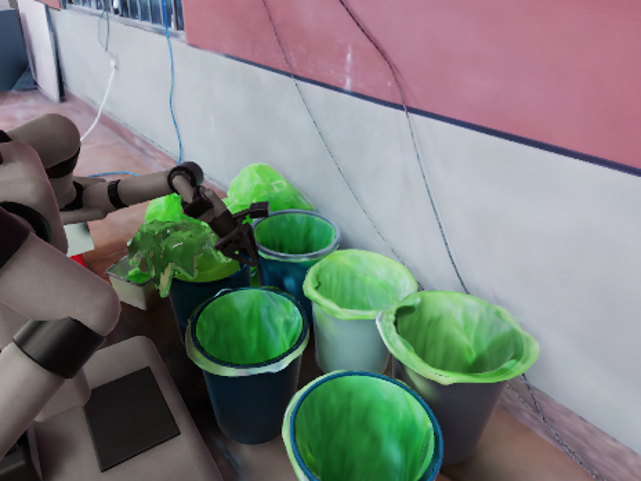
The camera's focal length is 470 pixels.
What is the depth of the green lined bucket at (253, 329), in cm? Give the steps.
True span ≈ 35.6 cm
Edge pixels: (247, 287), (247, 444)
Apparent span = 444 − 287 = 157 px
Distance = focal length × true span ÷ apparent span = 470 × 35.6 ÷ 157 = 106.6 cm
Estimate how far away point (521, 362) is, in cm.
90.8
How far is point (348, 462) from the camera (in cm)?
99.0
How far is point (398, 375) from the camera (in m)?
1.002
